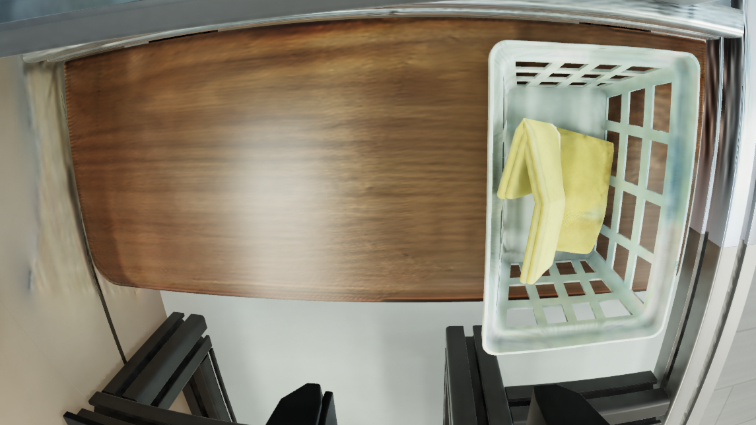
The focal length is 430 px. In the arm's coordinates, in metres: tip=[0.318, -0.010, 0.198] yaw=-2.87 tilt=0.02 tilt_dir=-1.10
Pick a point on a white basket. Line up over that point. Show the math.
White basket: pixel (553, 105)
Where the gripper would land: (428, 222)
Offset right in the picture ≈ 0.070 m
Offset up in the picture ≈ 0.069 m
Picture right, in the arm's axes = (cos(yaw), sin(yaw)) = (cos(-2.87), sin(-2.87)) = (-0.963, -0.268)
Picture up, in the arm's axes = (-sin(yaw), cos(yaw)) = (0.268, -0.963)
Move = offset right · picture right + offset up · picture up = 0.070 · (-0.963, -0.268) + 0.069 · (0.268, -0.963) = (-0.049, -0.085) m
Target = tip + move = (0.318, -0.010) + (-0.049, -0.085) = (0.269, -0.095) m
Length of the move = √((-0.049)² + (-0.085)²) = 0.098 m
Already lined up (within 0.02 m)? 0.098 ≥ 0.02, so no
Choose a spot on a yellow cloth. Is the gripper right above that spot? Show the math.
Yellow cloth: pixel (572, 220)
Where the gripper would land: (428, 222)
Offset right in the picture ≈ 0.081 m
Offset up in the picture ≈ 0.008 m
Picture right, in the arm's axes = (cos(yaw), sin(yaw)) = (cos(-2.87), sin(-2.87)) = (-0.963, -0.268)
Picture up, in the arm's axes = (-sin(yaw), cos(yaw)) = (0.268, -0.963)
Move = offset right · picture right + offset up · picture up = 0.081 · (-0.963, -0.268) + 0.008 · (0.268, -0.963) = (-0.076, -0.029) m
Target = tip + move = (0.318, -0.010) + (-0.076, -0.029) = (0.242, -0.039) m
Length of the move = √((-0.076)² + (-0.029)²) = 0.081 m
Lined up (within 0.02 m)? 0.081 ≥ 0.02, so no
